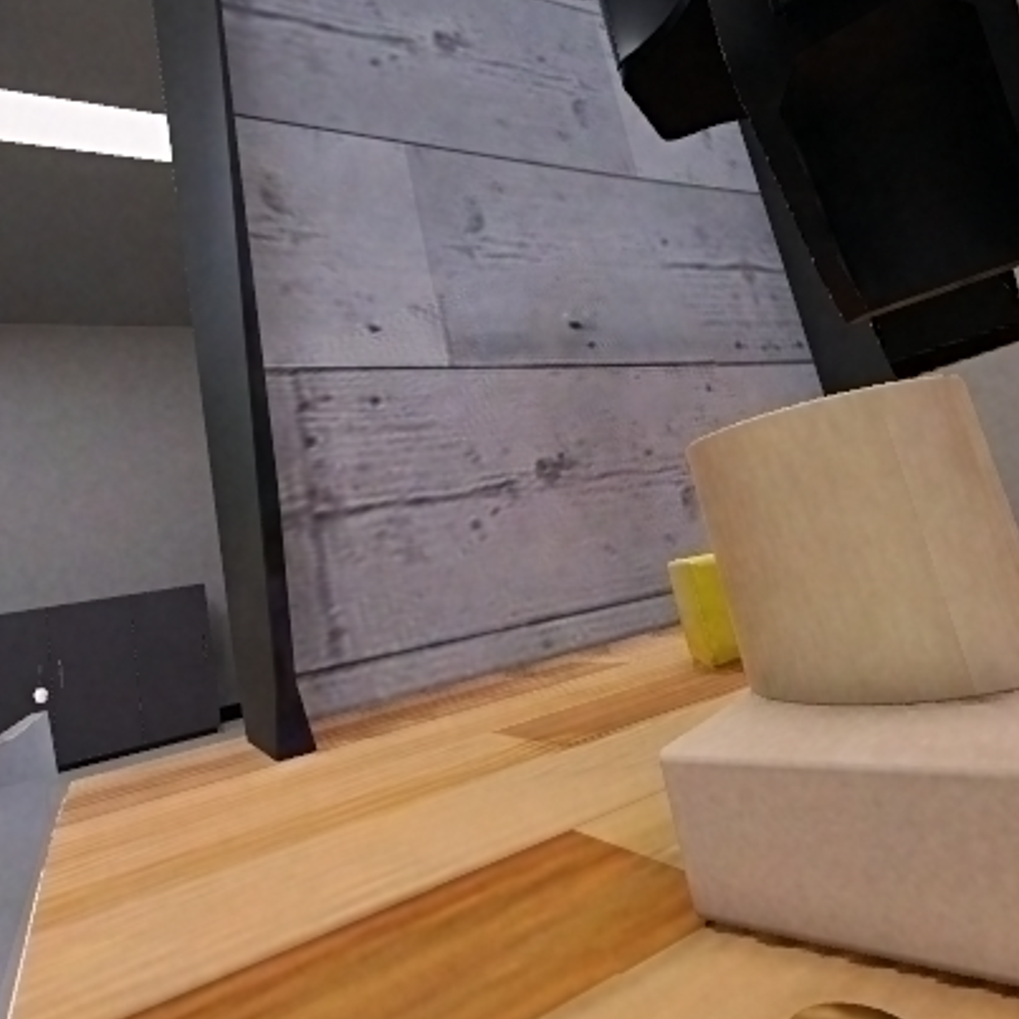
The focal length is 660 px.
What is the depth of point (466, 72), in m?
0.323
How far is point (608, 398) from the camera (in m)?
0.308
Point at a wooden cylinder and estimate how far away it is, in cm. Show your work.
Position in the image: (817, 537)
Endpoints: (831, 396), (914, 702)
Size in pixels = sqrt((914 - 831)**2 + (702 - 396)**2) = 317 px
True size ~ 3.0 cm
Distance from the camera = focal length * true size / size in pixels = 660 * 3.0 / 317 = 6.2 cm
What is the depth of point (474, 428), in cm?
27.1
